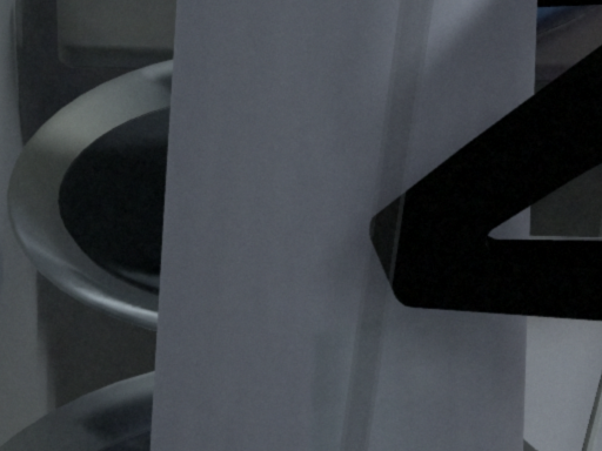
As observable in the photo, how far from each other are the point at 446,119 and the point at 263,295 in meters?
0.040

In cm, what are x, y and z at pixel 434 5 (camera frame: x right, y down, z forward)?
(1.9, -3.1, 25.0)

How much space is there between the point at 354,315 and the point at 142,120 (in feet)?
0.808

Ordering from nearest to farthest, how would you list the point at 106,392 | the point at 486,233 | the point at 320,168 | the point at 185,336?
1. the point at 486,233
2. the point at 320,168
3. the point at 185,336
4. the point at 106,392

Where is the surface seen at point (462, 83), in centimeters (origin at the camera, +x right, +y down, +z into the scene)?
(2.4, -2.1, 25.8)

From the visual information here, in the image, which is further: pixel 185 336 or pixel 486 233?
pixel 185 336

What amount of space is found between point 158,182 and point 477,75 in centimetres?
22.5

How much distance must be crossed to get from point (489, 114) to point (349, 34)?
28 millimetres

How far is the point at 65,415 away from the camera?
0.383 meters

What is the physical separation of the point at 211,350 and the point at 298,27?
5.9 cm

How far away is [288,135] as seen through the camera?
0.847 ft

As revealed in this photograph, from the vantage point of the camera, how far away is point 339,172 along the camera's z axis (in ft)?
0.850

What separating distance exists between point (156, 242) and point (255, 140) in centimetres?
19.2

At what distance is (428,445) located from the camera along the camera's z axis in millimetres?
284

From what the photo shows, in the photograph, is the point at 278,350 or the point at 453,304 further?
the point at 278,350

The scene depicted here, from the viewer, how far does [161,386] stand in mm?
300

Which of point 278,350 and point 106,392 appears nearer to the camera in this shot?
point 278,350

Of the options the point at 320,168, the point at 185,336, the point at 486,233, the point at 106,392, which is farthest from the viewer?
the point at 106,392

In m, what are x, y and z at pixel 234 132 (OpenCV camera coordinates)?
(-0.010, -0.014, 0.263)

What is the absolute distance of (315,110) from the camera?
10.05 inches

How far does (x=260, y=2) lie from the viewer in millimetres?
251

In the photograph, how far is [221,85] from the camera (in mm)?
262

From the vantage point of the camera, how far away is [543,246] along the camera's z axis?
24.5 cm
